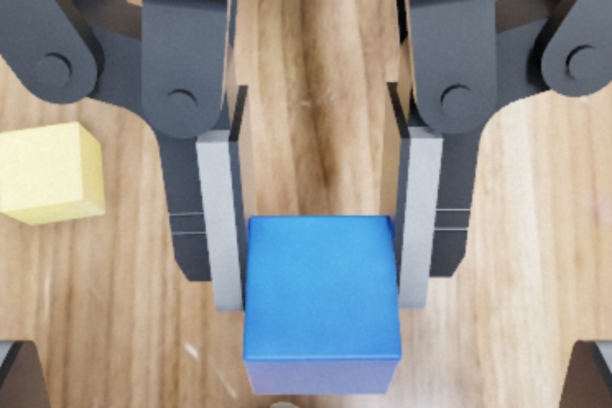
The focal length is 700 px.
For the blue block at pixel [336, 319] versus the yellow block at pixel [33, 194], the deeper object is the yellow block.
